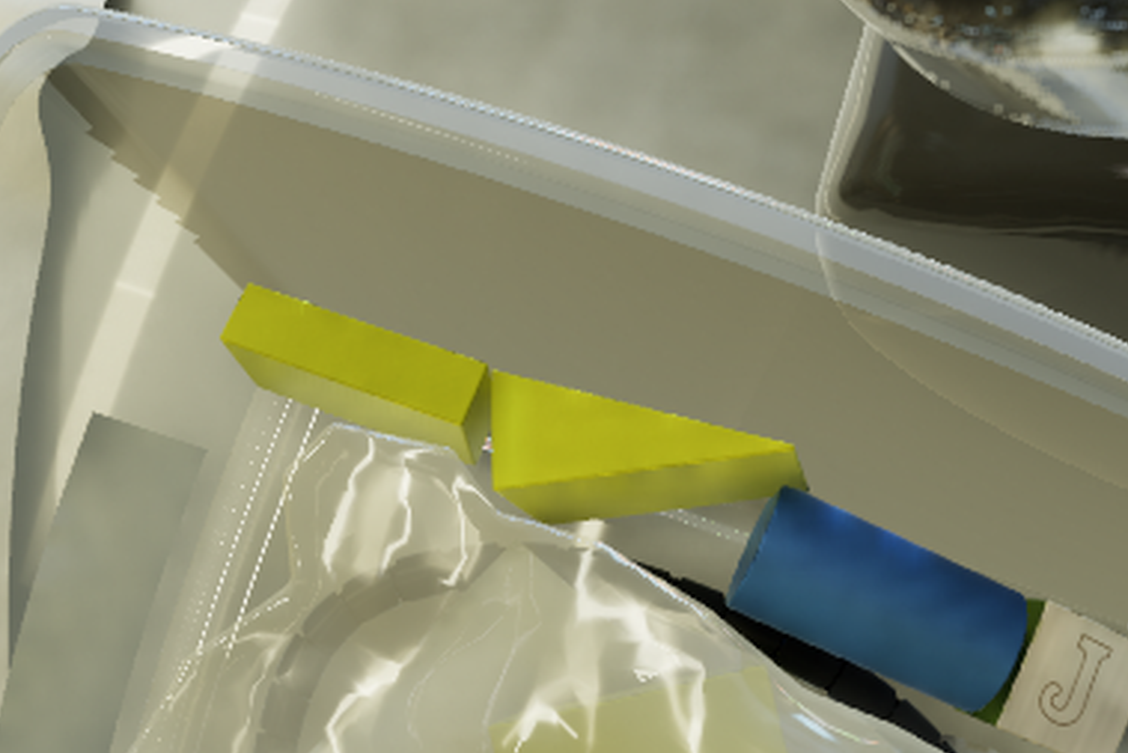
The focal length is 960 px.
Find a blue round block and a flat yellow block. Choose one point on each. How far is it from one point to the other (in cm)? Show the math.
Blue round block: pixel (837, 605), depth: about 18.7 cm
Flat yellow block: pixel (316, 358), depth: about 18.8 cm
Difference in the image plane: about 11.7 cm
Depth difference = 18.8 - 18.7 = 0.1 cm
Total distance = sqrt(difference in the image plane^2 + depth difference^2) = sqrt(11.7^2 + 0.1^2) = 11.7 cm
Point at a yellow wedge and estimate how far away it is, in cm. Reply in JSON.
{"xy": [561, 471], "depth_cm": 18.3}
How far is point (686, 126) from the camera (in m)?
0.24
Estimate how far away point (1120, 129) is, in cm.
9.6
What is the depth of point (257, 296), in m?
0.19
